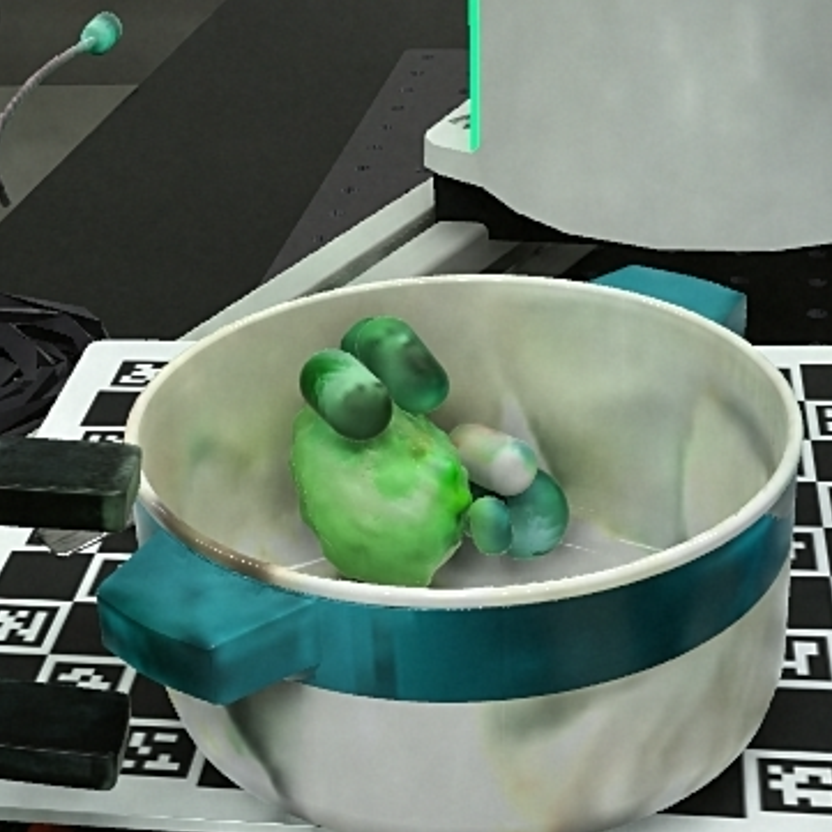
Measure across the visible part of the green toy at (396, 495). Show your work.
True size ≈ 5.2 cm
Edge pixels: (331, 350), (432, 575)
Size in the image = √((432 - 331)² + (575 - 350)²) = 247 px
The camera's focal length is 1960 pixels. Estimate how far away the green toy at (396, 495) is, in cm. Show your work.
Distance from the camera = focal length × true size / size in the image = 1960 × 5.2 / 247 = 41.3 cm
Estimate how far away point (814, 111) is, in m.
0.530
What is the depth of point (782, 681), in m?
0.384
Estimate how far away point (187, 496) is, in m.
0.404
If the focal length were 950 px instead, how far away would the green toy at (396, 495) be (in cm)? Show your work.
Distance from the camera = focal length × true size / size in the image = 950 × 5.2 / 247 = 20.0 cm
